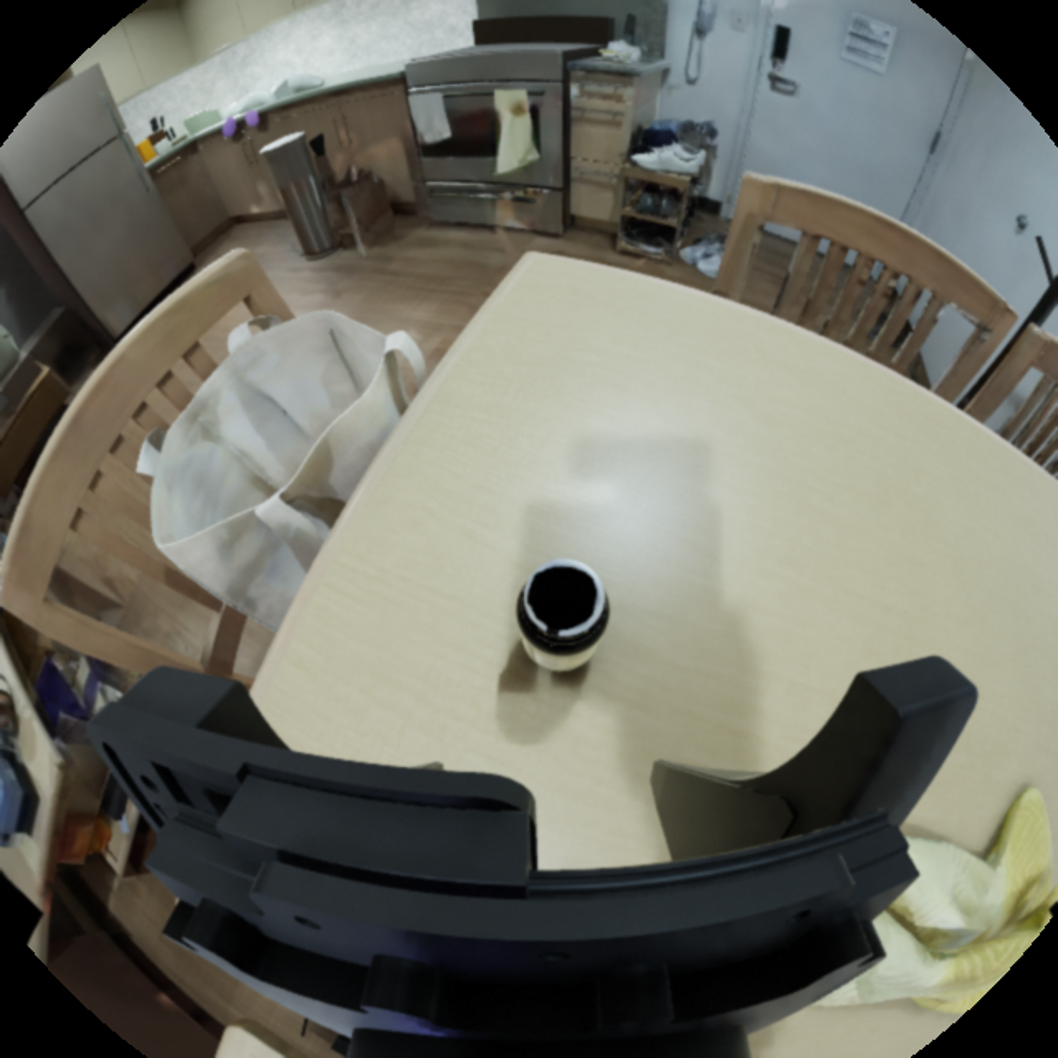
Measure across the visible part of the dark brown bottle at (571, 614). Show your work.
Actual span ≈ 4.5 cm
Edges: (515, 614), (610, 614)
Span in pixels = 610 − 515 = 95 px
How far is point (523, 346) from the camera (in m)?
0.39
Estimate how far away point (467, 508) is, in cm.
31.9
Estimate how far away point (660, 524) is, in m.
0.31
